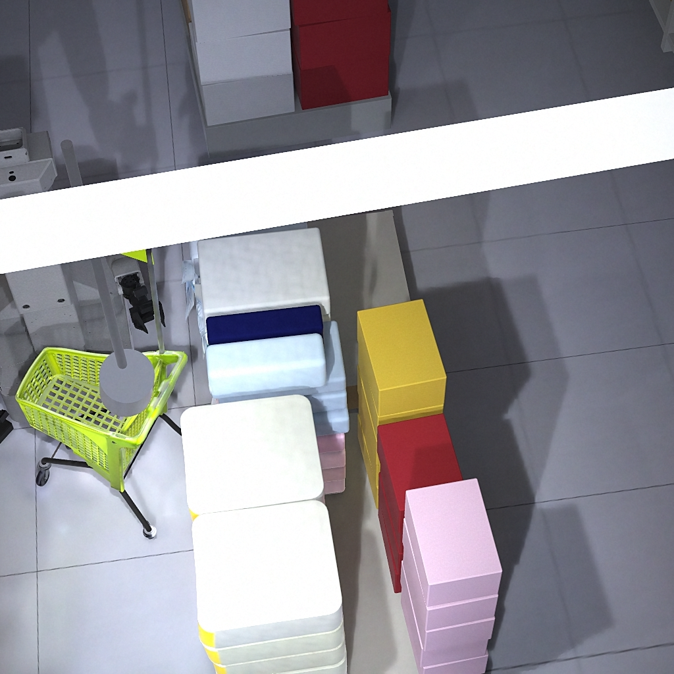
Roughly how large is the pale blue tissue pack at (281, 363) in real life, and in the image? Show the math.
True size: about 35.9 cm
Opposite edges: (207, 372), (325, 359)
Apparent size = sqrt((325 - 207)^2 + (372 - 359)^2) = 119 px
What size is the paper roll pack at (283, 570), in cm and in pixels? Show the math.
True size: about 40.0 cm
Opposite edges: (196, 582), (336, 564)
Apparent size = sqrt((336 - 196)^2 + (582 - 564)^2) = 141 px
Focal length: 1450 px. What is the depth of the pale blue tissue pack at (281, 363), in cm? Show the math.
Distance = focal length * true size / apparent size = 1450 * 35.9 / 119 = 437.4 cm
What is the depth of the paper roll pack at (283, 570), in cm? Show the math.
Distance = focal length * true size / apparent size = 1450 * 40.0 / 141 = 411.3 cm
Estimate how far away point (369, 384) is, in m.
4.611
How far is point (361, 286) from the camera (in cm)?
560.5
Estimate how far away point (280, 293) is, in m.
4.547
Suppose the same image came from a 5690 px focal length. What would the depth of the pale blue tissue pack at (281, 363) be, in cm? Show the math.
Distance = focal length * true size / apparent size = 5690 * 35.9 / 119 = 1716.6 cm
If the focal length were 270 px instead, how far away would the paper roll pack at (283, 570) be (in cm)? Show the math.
Distance = focal length * true size / apparent size = 270 * 40.0 / 141 = 76.6 cm
